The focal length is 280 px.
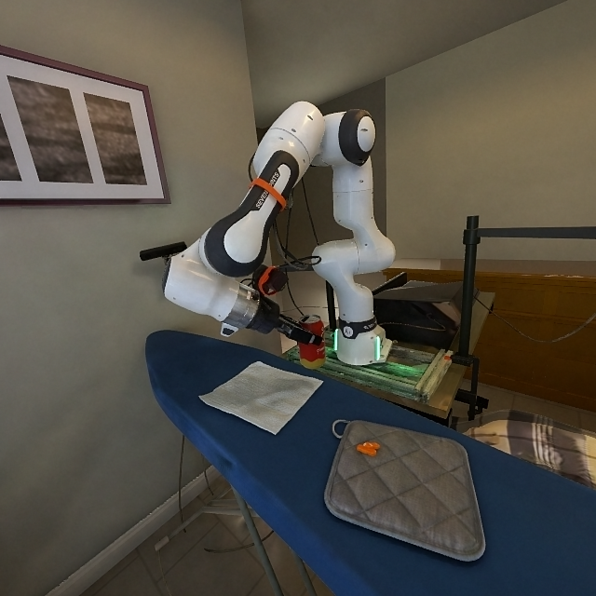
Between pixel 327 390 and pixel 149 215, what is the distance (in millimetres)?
983

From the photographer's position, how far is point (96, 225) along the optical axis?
1007 millimetres

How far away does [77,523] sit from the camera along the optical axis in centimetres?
106.5

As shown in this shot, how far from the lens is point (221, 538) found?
123.2 centimetres

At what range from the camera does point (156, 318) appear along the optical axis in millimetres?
1203

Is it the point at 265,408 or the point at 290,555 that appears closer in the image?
the point at 265,408

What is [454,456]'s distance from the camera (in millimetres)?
474

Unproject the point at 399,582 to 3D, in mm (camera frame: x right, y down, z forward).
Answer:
(117, 327, 322)

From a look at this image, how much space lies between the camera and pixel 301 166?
0.56m

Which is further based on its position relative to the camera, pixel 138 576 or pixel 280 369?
pixel 138 576

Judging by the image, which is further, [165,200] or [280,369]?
[165,200]

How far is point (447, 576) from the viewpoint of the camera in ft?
1.06

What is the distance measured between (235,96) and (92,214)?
2.922 ft

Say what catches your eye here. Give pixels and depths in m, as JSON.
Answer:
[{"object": "red soda can", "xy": [310, 353], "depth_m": 0.648}, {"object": "white cloth", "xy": [252, 387], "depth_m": 0.722}]

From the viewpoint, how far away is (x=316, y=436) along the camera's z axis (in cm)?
55.1

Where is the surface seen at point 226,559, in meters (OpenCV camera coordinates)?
(-0.293, 1.076, 1.154)

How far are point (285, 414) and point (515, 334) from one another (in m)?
1.97

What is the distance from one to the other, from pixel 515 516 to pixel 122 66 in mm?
1600
